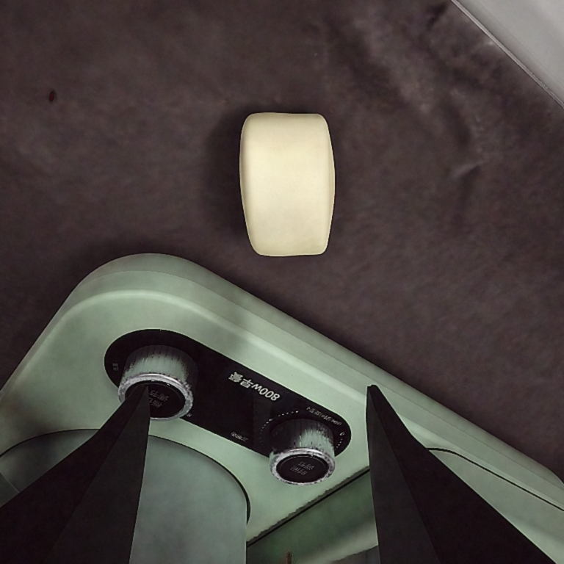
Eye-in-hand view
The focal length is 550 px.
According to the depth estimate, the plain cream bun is 21 cm from the camera.
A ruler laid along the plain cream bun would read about 6 cm.
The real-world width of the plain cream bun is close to 4 cm.
